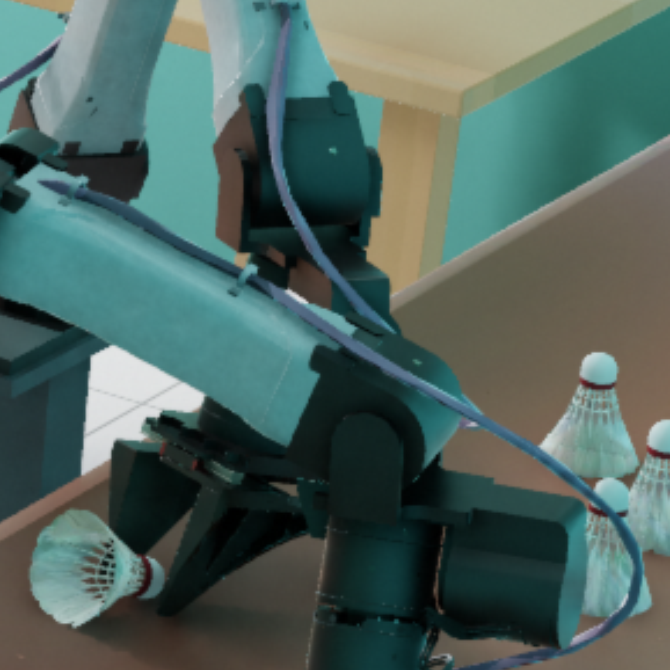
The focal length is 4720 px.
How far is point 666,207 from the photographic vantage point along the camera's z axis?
11.211 feet

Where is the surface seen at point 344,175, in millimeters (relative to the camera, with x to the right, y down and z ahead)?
(5, -89, 2630)

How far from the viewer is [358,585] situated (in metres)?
2.301

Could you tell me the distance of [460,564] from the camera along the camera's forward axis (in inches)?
90.12

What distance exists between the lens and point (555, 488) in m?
2.893

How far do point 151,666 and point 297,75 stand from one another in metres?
0.341

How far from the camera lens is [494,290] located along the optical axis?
3.213 m

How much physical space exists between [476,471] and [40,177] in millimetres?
648

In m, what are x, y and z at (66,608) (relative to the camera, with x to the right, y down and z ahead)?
(-0.151, 0.153, 2.642)

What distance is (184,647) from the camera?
2.617m

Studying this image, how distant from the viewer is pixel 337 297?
2.569 m

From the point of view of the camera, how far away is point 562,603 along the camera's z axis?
7.487ft

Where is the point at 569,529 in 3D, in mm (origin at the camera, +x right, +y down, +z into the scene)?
(113, 94, 2278)

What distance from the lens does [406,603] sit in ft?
7.561
